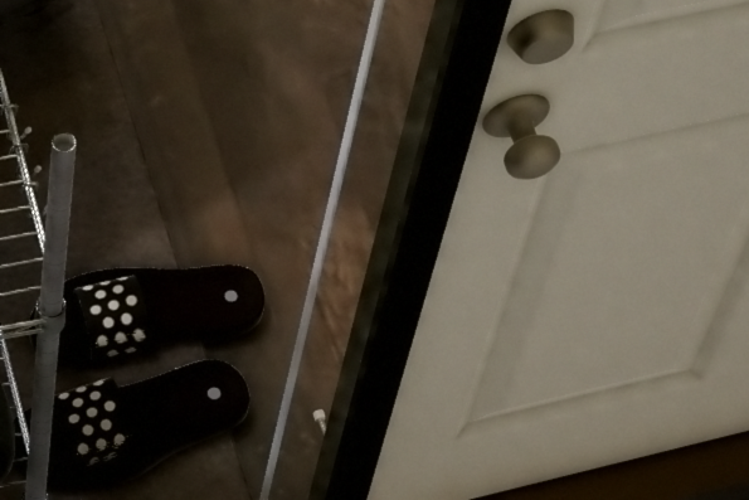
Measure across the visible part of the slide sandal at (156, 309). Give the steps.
True size ≈ 9.5 cm
Edges: (149, 268), (163, 343)
Size in the image = √((163 - 149)² + (343 - 268)²) = 76 px
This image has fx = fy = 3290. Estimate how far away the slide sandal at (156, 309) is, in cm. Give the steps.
Distance from the camera = focal length · true size / size in the image = 3290 · 9.5 / 76 = 411.2 cm
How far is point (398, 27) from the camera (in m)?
4.16
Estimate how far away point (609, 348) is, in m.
3.52
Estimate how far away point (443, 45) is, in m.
2.87
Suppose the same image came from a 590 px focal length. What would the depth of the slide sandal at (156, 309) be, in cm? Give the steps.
Distance from the camera = focal length · true size / size in the image = 590 · 9.5 / 76 = 73.8 cm
